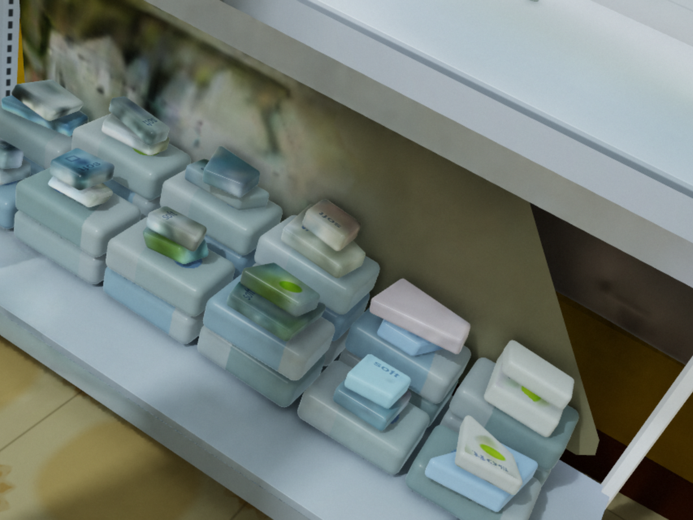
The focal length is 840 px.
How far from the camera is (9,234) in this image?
127.2cm

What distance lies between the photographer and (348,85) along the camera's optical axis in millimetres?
1111

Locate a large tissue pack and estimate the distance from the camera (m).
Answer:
(314, 409), 1.109 m

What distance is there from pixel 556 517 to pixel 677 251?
39.6cm

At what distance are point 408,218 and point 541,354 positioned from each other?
260 mm

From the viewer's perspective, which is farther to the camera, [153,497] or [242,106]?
[242,106]

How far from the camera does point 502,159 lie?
1049mm

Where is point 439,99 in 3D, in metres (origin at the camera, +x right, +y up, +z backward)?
(0.074, 0.127, -0.664)

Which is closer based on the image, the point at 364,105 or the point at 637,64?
the point at 637,64

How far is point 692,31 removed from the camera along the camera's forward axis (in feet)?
2.883

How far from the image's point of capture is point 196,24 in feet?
3.898

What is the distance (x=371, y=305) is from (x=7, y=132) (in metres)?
0.651

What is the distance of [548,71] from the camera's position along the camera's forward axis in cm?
70.8

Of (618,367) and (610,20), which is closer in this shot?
(610,20)

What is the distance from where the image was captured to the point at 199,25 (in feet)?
3.892

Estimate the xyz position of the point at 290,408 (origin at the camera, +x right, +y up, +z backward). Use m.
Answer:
(-0.076, -0.202, -1.149)

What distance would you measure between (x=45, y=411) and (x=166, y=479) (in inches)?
8.03

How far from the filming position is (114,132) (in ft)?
4.114
